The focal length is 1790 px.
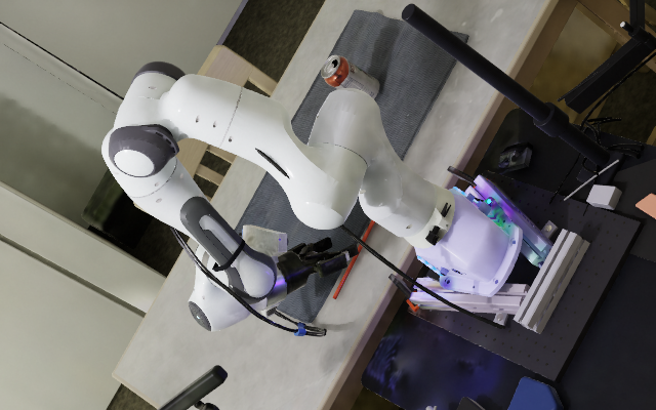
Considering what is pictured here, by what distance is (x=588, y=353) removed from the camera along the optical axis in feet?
9.815

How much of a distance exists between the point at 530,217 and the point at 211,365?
85.5cm

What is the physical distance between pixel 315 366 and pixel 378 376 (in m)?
0.172

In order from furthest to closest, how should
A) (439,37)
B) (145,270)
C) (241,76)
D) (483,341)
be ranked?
1. (145,270)
2. (241,76)
3. (483,341)
4. (439,37)

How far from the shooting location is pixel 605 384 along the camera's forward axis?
9.614 feet

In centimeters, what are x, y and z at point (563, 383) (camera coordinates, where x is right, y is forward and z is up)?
(39.3, 300.2, -29.9)

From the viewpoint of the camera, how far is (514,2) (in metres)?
3.568

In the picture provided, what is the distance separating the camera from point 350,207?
300.9 centimetres

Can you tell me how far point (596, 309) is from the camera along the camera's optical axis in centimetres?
301.6

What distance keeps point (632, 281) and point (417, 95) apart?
0.817 meters

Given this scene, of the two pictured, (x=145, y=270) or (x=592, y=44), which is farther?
(x=145, y=270)

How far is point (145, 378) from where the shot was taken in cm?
391.8

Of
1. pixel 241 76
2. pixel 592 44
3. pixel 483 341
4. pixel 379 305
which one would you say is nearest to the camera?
pixel 483 341

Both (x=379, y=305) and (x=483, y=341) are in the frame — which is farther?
(x=379, y=305)

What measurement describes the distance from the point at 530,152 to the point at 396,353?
45.1cm

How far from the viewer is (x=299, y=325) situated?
3531 millimetres

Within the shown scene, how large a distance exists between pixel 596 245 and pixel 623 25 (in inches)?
15.24

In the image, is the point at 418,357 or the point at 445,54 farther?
the point at 445,54

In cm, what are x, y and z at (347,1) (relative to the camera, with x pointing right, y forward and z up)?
(4.5, 403.1, 45.7)

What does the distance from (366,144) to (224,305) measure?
0.500m

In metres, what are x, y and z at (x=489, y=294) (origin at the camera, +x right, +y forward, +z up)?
(0.281, 3.120, -0.156)

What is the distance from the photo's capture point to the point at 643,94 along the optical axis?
432.6cm

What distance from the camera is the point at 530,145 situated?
3.344m
